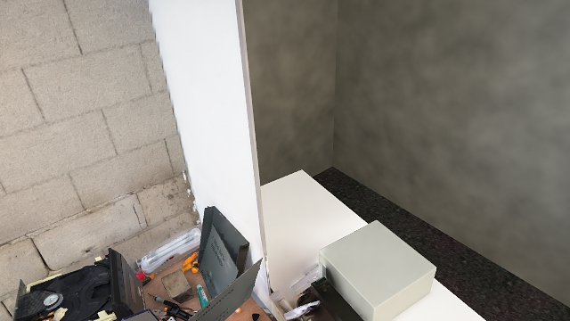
> What's the camera depth reading for the spot at (399, 312)?
4.5 feet
> Depth of the spot at (418, 275) minus depth of the grey vented side panel seen at (226, 306)?
0.7 feet
> From this vantage point, how far off is the spot at (373, 308)?
4.1 feet
> Relative to the camera, is the white emergency lamp seen at (186, 247) farther off than the greyish beige block seen at (183, 292)? Return a boolean.
true
> If I'm looking through this camera, how far away is the spot at (41, 319)?
3.9 feet
> how far is the white emergency lamp seen at (186, 247) from the greyish beige block seen at (183, 292) in real life
0.9 feet
> From this vantage point, how far off is the pale grey casing seen at (393, 287)?
4.3 feet
